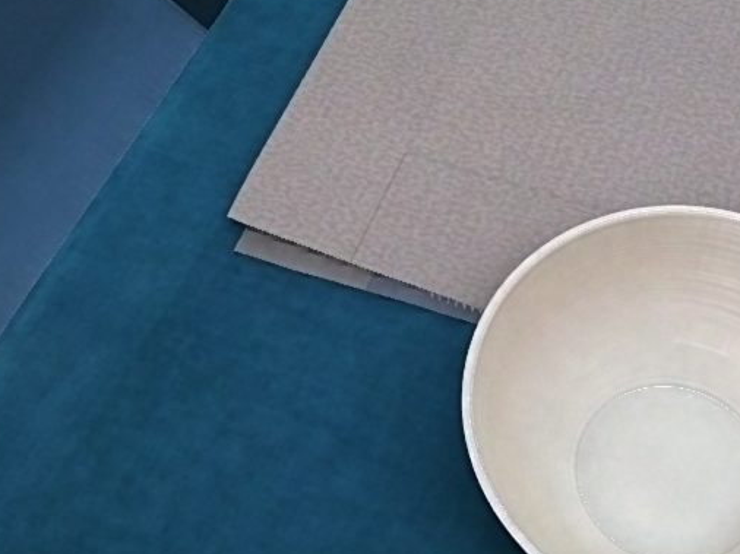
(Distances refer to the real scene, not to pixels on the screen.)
How far is point <41, 436> away from point <645, 502>?
I'd say 19 centimetres.

Point <645, 502> or point <214, 279>, farther from camera?
Point <214, 279> is the farther one.

How far into the scene is point <236, 272>, counting from the camera?
Approximately 42 centimetres.

